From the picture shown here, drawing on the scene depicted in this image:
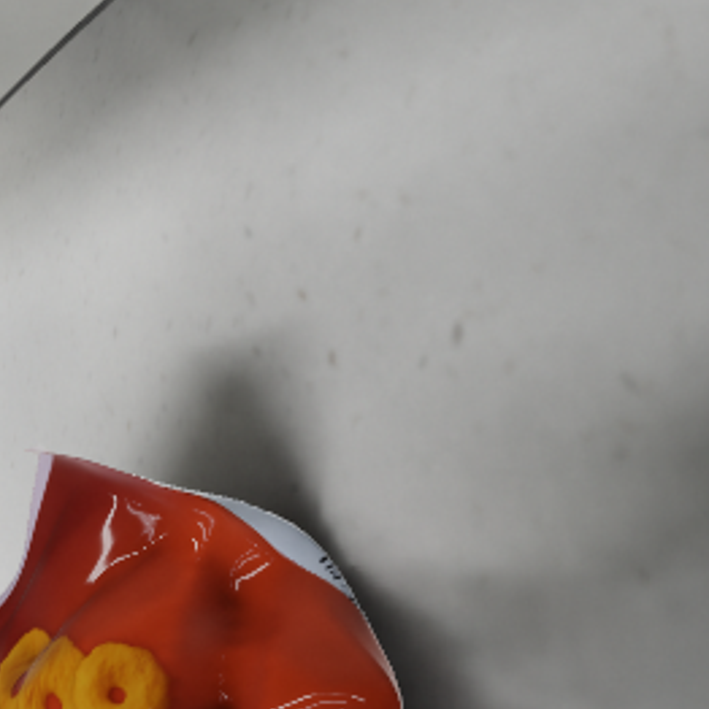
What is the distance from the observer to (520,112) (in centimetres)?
14.0

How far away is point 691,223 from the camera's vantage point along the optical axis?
0.117m

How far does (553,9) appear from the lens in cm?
13.4

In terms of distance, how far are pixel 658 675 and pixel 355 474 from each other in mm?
75

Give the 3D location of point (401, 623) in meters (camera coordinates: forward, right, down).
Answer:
(0.153, 0.010, 0.054)

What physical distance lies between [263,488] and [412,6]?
0.115 meters

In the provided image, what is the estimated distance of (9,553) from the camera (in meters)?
0.291

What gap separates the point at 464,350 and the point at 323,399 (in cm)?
3.9

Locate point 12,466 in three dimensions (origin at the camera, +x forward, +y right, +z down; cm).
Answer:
(29.0, -13.5, 4.5)

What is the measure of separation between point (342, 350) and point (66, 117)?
6.72 inches

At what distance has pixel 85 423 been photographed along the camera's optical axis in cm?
24.7

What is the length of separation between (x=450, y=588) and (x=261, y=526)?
0.042 metres

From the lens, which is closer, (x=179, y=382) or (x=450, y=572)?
(x=450, y=572)

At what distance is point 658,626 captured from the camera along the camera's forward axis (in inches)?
4.60

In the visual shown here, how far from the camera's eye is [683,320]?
0.118 meters

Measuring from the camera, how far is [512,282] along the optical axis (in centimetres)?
14.0

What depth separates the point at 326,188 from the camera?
17.4 centimetres

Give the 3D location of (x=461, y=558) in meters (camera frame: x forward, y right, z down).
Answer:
(0.145, 0.021, 0.038)

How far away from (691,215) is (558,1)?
0.049m
